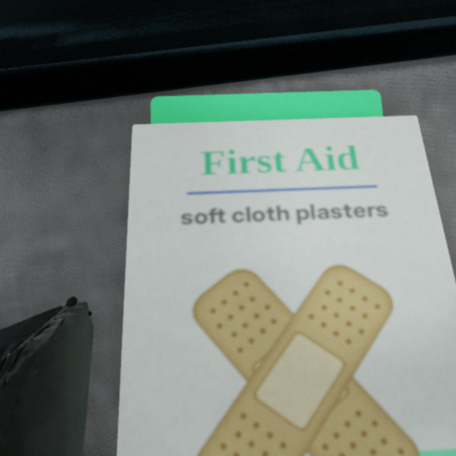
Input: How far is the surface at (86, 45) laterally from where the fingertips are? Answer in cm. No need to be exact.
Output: 5 cm left
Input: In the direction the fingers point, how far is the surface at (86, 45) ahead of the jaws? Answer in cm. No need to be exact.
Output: 8 cm
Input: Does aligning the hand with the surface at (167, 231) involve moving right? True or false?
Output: False
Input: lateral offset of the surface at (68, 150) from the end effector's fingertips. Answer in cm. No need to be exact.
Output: 5 cm left
